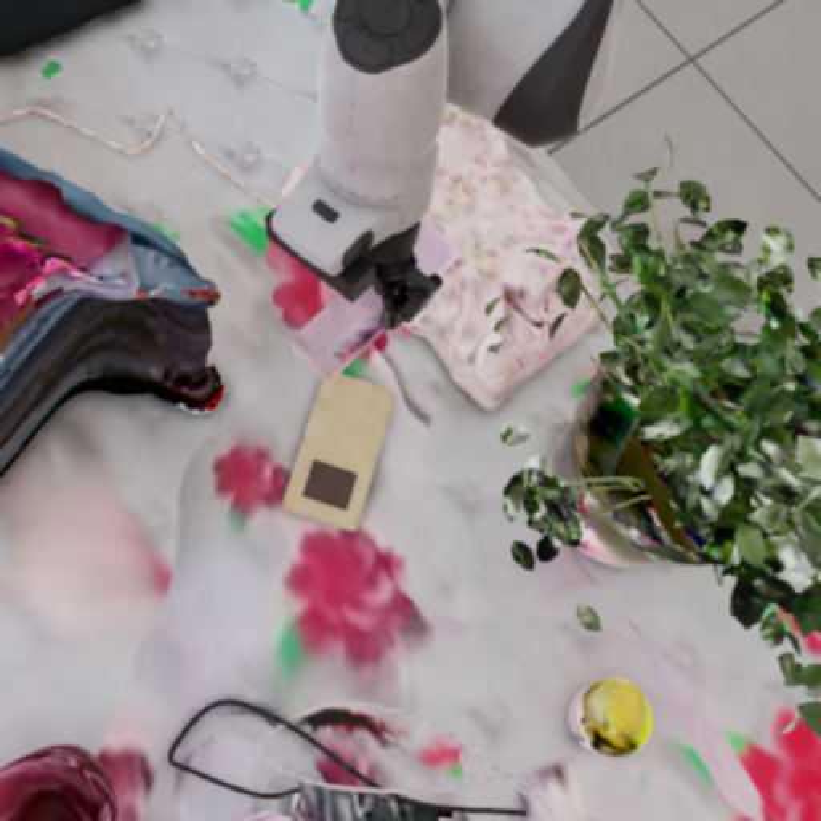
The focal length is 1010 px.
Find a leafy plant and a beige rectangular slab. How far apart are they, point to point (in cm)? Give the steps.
Leafy plant: at (715, 481), depth ≈ 73.0 cm
Beige rectangular slab: at (340, 411), depth ≈ 101.8 cm
Gap in the image plane ≈ 29.5 cm
Depth gap = 101.8 − 73.0 = 28.8 cm
Distance = √(gap in the image plane² + depth gap²) = √(29.5² + 28.8²) = 41.2 cm
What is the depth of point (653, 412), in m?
0.775
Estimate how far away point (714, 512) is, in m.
0.754
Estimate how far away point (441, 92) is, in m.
0.666
